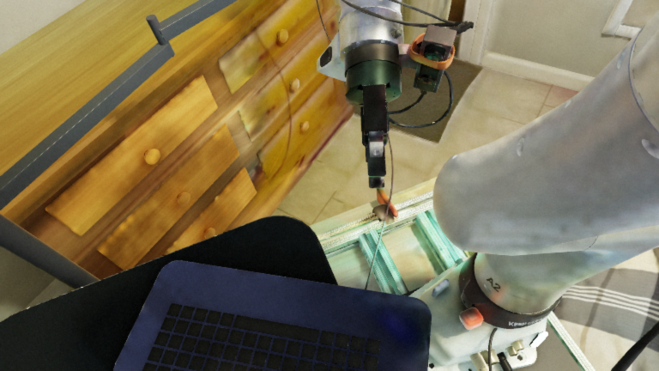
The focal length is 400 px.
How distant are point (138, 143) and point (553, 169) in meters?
0.989

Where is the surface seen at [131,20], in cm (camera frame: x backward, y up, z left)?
(-114.8, 47.3, 56.7)

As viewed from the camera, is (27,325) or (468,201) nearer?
(468,201)

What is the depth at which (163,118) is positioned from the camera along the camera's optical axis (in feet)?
3.477

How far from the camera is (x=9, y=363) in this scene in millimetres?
541

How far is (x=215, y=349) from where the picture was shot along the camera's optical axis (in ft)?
1.631

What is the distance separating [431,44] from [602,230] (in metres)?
0.287

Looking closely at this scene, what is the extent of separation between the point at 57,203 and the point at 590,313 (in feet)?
3.782

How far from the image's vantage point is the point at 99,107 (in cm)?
57.9

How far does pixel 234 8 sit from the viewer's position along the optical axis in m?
1.122

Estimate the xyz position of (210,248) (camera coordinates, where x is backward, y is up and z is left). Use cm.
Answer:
(-61.1, -9.6, 18.1)

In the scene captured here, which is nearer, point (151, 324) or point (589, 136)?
point (589, 136)

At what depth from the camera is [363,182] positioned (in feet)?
5.849

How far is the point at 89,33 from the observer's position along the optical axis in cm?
113.0

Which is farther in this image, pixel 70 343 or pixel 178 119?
pixel 178 119

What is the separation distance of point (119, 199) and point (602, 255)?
1.046 metres

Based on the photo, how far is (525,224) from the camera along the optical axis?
0.324 m
